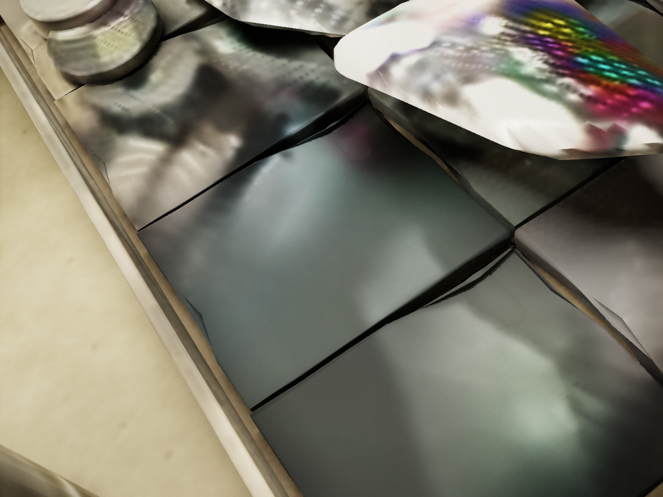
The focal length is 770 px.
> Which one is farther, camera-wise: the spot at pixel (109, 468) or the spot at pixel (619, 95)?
the spot at pixel (109, 468)
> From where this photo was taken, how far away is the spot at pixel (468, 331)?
roughly 18.0cm
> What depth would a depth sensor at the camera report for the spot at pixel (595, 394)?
roughly 16.5cm
